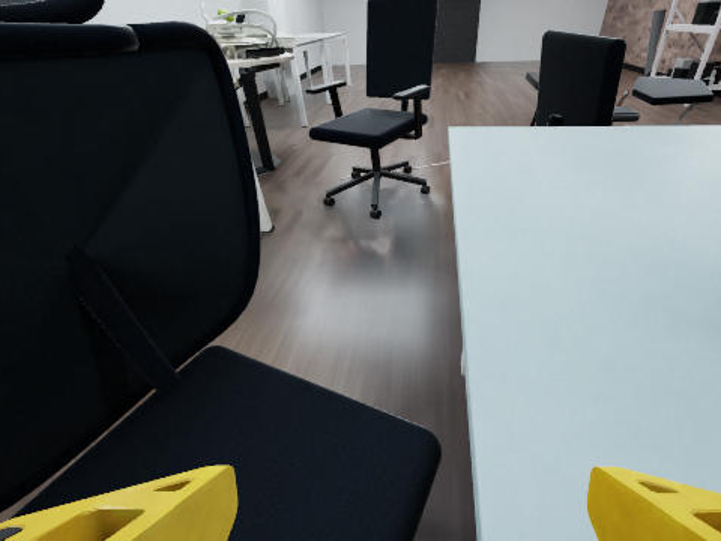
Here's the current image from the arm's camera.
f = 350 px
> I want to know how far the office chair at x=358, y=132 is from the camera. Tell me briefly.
Approximately 1794 mm.
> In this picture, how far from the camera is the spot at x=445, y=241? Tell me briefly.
Approximately 1769 mm.
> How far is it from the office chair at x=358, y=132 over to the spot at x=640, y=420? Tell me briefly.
I'd say 1782 mm.
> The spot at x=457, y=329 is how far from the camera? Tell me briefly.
That's 1271 mm.
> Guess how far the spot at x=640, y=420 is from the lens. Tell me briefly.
It's about 212 mm away.
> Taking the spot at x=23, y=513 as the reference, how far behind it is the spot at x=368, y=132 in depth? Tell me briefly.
Looks like 1293 mm.
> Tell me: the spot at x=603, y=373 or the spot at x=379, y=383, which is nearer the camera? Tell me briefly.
It looks like the spot at x=603, y=373 is nearer.
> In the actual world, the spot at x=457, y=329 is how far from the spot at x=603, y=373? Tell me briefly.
Close to 1054 mm.
